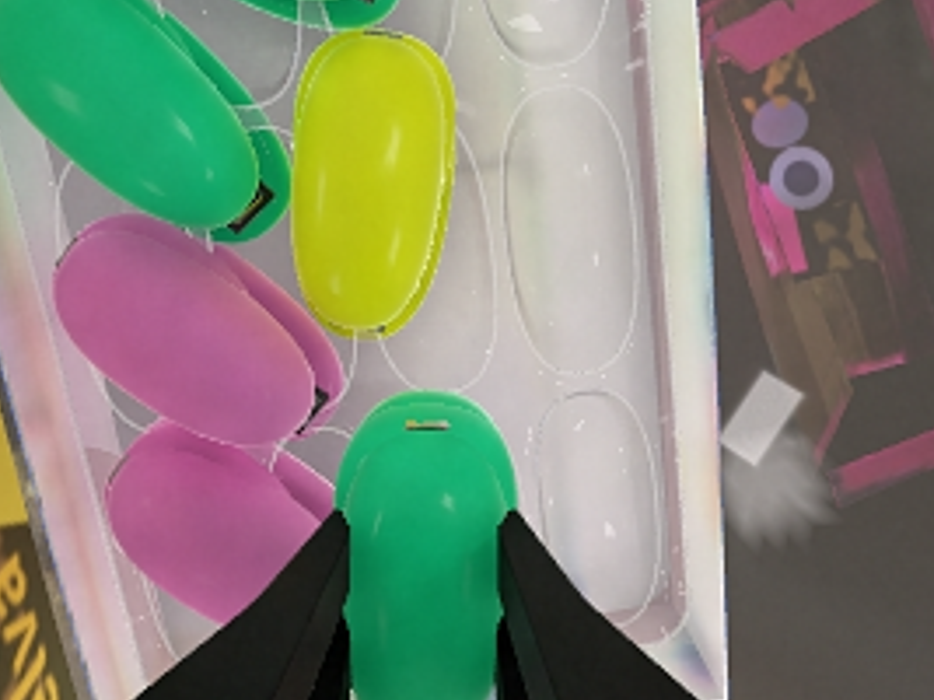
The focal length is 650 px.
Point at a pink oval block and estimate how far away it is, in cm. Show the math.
Pixel: (159, 285)
Edges: (73, 241), (307, 416)
Span in the image = √((307 - 73)² + (416 - 241)²) = 292 px
Actual span ≈ 5.2 cm
Distance = focal length × actual span / span in the image = 650 × 5.2 / 292 = 11.6 cm
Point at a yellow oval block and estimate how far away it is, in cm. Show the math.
Pixel: (369, 152)
Edges: (372, 28), (372, 328)
Span in the image = 328 - 28 = 300 px
Actual span ≈ 5.3 cm
Distance = focal length × actual span / span in the image = 650 × 5.3 / 300 = 11.5 cm
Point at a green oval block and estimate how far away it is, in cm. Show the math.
Pixel: (414, 596)
Edges: (350, 568), (496, 568)
Span in the image = 496 - 350 = 146 px
Actual span ≈ 2.1 cm
Distance = focal length × actual span / span in the image = 650 × 2.1 / 146 = 9.3 cm
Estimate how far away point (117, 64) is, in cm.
10.4
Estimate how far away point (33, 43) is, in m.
0.104
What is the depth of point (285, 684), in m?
0.062
